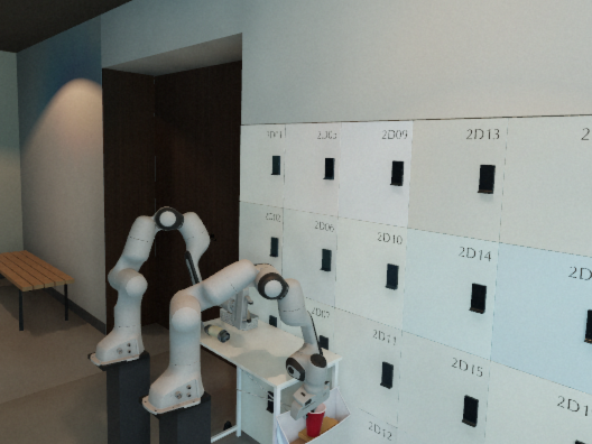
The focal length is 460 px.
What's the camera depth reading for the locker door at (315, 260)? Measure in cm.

227 cm

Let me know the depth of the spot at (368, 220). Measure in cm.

200 cm

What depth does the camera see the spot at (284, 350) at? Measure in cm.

223 cm

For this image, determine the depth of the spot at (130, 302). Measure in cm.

207 cm

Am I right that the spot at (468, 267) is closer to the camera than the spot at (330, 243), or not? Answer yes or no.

yes

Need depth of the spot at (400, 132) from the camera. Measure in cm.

184 cm

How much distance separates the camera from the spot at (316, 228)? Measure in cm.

224 cm

